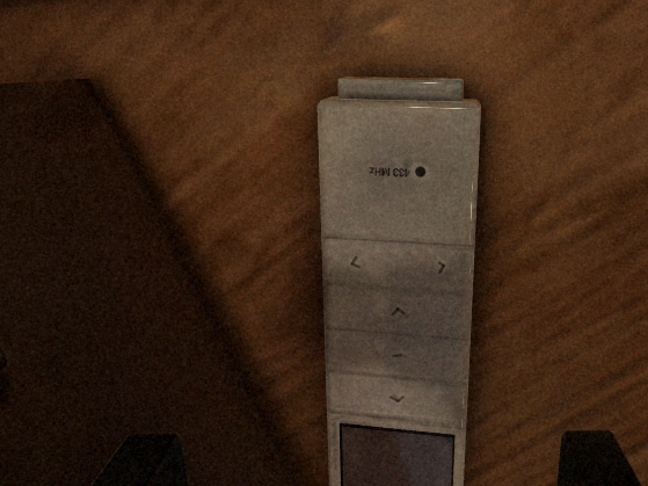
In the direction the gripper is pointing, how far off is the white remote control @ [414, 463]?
0.069 m

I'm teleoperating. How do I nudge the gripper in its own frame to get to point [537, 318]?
right: 0.045 m / down: 0.011 m / forward: 0.079 m

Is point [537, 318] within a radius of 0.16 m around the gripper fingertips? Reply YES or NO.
YES

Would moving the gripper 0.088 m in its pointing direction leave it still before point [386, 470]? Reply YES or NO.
NO

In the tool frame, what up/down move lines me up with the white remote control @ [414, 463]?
down: 0.054 m

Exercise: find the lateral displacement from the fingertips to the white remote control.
right: 0.008 m

